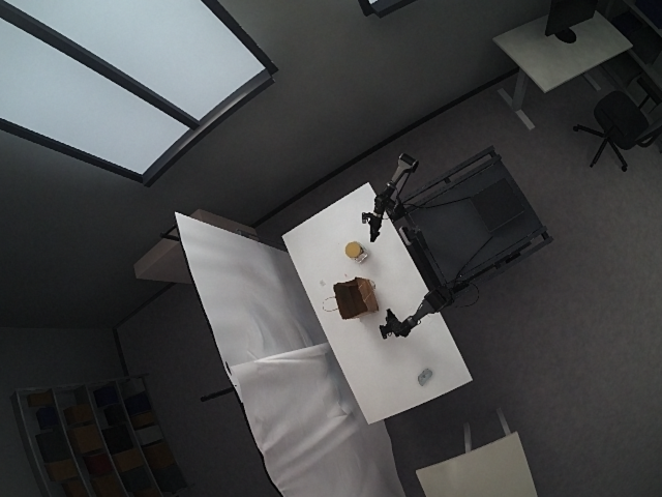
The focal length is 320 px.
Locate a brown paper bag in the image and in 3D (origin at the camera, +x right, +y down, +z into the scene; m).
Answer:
[351,296], at (0.124, 0.296, 1.947)

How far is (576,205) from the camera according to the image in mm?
2121

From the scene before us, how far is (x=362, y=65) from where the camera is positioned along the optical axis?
1813 mm

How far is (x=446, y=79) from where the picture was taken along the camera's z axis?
2.236 metres

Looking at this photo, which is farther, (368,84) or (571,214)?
(571,214)

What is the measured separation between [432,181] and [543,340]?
1.587 m

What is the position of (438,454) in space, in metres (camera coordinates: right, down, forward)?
(0.917, 1.758, 2.232)

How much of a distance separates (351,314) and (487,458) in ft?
4.269

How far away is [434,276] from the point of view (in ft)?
7.603

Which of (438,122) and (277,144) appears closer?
(277,144)

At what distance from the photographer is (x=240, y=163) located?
220.8cm

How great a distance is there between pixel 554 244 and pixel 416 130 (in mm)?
1590

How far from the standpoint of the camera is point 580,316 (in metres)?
1.994

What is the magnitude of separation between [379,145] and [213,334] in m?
2.217

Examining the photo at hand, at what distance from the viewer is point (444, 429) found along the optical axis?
225.9cm

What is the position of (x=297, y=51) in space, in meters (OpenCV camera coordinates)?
(-0.185, -1.087, 1.522)

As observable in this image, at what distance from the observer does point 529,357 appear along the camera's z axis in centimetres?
211.3

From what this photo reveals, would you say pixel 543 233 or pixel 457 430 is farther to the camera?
pixel 457 430
